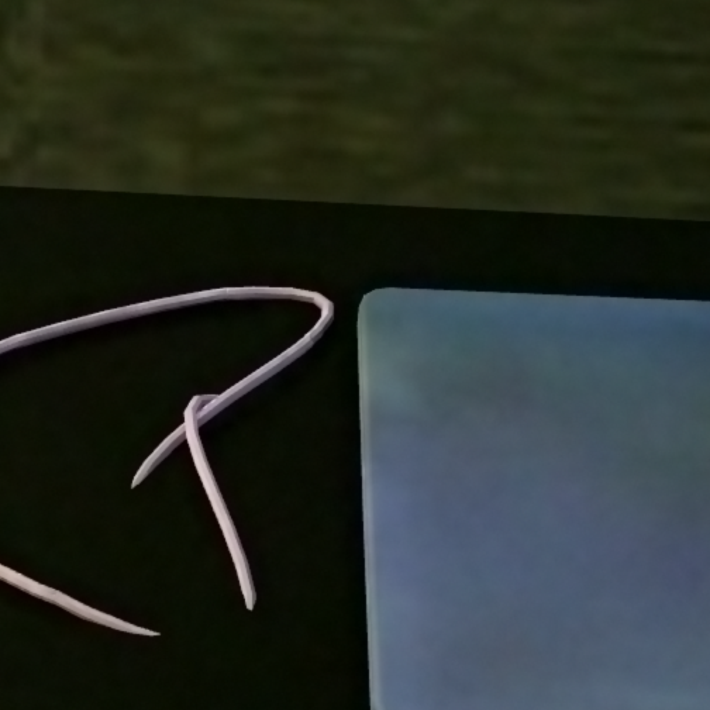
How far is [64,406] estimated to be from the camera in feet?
4.78

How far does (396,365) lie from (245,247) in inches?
3.79

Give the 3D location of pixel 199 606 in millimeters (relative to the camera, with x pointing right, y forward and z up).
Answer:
(-49, 1380, -79)

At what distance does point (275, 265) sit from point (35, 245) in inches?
3.31

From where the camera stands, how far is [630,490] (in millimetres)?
1426

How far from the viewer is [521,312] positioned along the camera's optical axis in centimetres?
150.1

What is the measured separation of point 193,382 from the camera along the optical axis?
1474 millimetres

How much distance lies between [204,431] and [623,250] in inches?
7.47

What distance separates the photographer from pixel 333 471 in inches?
56.73

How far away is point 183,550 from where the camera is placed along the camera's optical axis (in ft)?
4.60

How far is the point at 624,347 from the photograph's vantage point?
4.886 feet

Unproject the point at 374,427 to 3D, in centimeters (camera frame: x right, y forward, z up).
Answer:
(0.6, 144.1, -2.4)

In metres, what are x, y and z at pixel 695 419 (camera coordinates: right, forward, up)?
(0.113, 1.460, -0.021)

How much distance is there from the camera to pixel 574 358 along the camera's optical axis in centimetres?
148.2

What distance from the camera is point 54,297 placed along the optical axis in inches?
59.28
